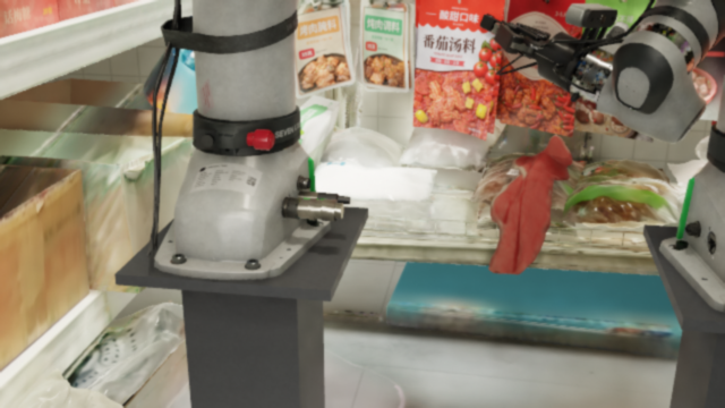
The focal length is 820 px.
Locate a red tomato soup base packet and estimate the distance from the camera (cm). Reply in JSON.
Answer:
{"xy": [459, 94], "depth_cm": 136.4}

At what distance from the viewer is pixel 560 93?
140.6 centimetres

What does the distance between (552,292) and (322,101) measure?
0.55 meters

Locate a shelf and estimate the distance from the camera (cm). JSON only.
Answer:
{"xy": [386, 243], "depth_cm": 134.7}

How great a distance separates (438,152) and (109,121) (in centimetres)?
56.9

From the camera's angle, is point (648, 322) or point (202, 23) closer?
point (202, 23)

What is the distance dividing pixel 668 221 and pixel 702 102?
264 millimetres

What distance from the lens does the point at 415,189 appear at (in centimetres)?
136.7

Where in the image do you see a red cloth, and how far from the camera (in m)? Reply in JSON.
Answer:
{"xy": [520, 221], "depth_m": 1.289}

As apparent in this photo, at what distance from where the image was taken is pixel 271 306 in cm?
88.6

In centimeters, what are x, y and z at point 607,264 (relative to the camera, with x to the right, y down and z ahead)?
(38.6, 9.5, 129.0)

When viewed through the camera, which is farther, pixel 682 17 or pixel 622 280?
pixel 622 280

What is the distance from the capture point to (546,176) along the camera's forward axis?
128.6 centimetres

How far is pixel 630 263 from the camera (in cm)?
128.4

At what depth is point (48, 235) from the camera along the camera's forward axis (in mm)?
1023

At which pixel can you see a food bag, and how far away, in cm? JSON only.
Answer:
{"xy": [634, 194], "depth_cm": 135.8}

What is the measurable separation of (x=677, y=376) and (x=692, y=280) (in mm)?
195

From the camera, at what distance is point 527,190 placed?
50.81 inches

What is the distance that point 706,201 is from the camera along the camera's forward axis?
844mm

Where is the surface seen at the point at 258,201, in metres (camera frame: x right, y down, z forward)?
(-0.107, -0.003, 0.848)

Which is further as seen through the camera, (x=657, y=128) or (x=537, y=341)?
(x=537, y=341)
